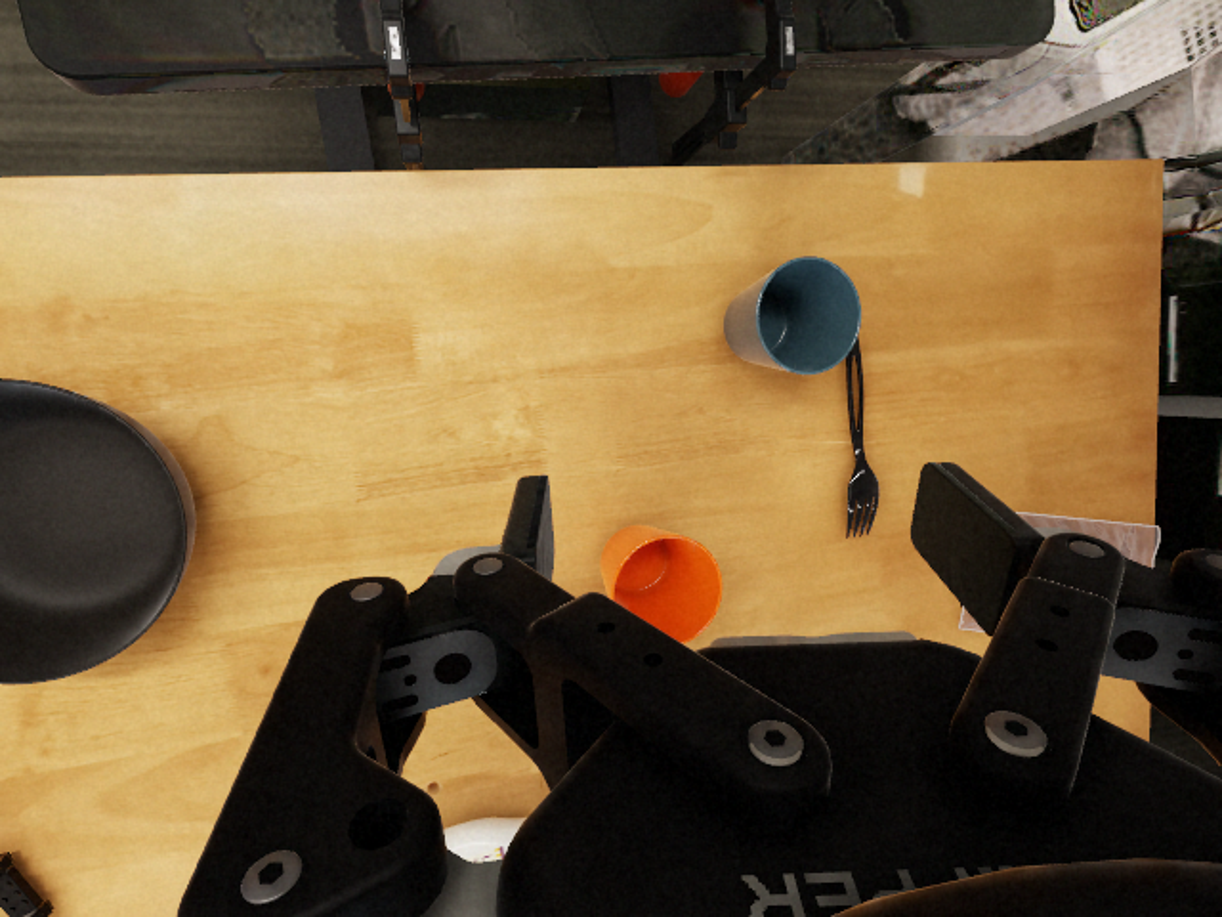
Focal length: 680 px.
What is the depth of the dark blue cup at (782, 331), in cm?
46.0
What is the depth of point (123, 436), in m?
0.43
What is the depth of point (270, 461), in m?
0.46
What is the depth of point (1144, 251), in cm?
60.1
